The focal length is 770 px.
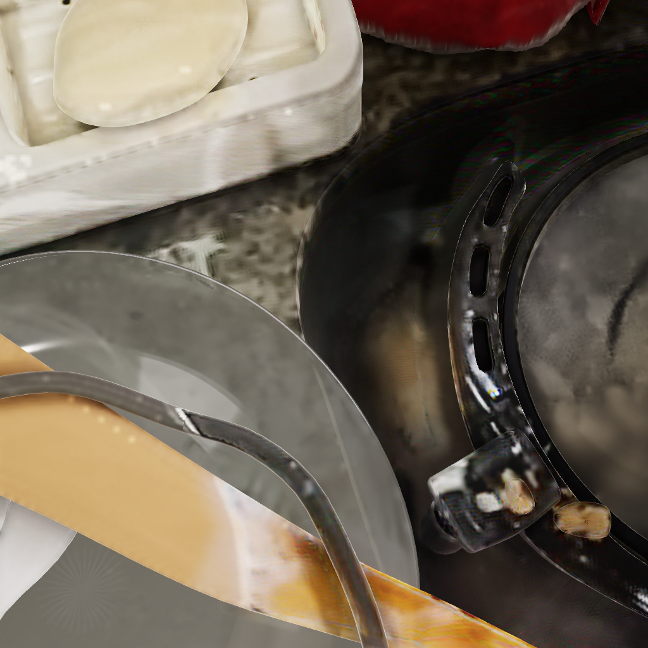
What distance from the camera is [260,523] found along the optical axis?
0.239m

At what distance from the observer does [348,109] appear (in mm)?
295

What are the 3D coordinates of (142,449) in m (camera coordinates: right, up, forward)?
(-0.058, -0.040, 0.246)

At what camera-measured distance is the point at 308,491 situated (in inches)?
8.91

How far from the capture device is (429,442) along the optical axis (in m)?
0.418

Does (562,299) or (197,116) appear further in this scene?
(562,299)

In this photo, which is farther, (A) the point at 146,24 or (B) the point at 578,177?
(B) the point at 578,177

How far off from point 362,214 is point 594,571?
0.192 metres

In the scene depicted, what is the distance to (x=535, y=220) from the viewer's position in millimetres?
367

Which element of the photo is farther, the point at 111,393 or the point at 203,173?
the point at 203,173

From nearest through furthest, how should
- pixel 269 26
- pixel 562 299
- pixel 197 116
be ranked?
pixel 197 116 → pixel 269 26 → pixel 562 299

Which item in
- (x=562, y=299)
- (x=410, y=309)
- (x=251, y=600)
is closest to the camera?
(x=251, y=600)

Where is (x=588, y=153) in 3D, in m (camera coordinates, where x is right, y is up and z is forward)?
(0.143, 0.092, 0.414)

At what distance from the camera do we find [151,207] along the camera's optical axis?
31.7 centimetres

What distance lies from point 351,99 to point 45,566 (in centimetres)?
19.9

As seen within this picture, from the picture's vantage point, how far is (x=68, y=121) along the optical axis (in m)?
0.288

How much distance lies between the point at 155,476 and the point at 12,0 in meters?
0.198

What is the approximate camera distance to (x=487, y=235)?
344 millimetres

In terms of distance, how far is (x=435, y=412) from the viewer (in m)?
0.423

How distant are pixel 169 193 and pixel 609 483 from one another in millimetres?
233

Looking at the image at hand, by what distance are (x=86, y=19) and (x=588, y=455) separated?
282 millimetres

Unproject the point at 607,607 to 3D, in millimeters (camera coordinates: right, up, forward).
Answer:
(143, -143, 388)

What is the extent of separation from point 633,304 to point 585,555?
0.129 meters
